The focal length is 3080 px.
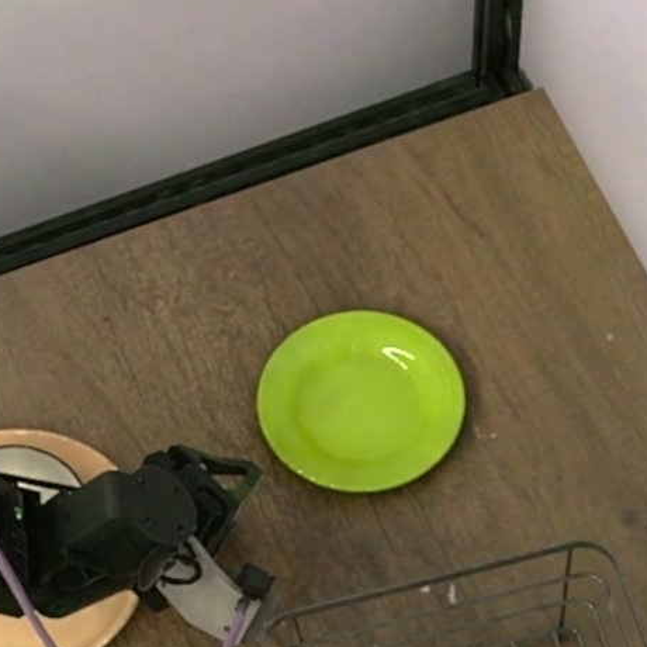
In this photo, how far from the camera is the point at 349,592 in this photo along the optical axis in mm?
2198

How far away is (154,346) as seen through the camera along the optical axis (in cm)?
230.6

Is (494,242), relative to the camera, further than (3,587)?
Yes

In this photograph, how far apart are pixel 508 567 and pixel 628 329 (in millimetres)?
220

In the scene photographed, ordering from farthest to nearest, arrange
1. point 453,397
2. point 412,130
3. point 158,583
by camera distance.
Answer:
1. point 412,130
2. point 453,397
3. point 158,583

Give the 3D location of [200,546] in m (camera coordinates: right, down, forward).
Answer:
(-0.084, 0.152, 2.097)

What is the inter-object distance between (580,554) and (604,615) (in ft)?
0.17

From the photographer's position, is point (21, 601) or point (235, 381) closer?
point (21, 601)

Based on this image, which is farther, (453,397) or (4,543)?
(453,397)

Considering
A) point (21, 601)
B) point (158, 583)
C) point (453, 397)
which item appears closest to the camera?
point (21, 601)

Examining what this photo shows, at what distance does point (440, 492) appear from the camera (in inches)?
88.14

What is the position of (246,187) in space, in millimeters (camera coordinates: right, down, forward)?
(-60, -106, 2404)

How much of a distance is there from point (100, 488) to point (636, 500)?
1.461ft

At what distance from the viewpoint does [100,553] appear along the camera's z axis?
200.8 centimetres

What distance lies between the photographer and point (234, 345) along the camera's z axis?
2.31 meters

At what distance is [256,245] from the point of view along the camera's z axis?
7.714 feet

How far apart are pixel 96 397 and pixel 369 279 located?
8.95 inches

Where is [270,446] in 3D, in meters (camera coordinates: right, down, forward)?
(-0.039, 0.090, 2.261)

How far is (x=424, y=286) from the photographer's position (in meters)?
2.33

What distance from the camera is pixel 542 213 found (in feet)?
7.75

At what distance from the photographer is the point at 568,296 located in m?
2.32

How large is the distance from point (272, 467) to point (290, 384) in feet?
0.21

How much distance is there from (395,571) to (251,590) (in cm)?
15.5
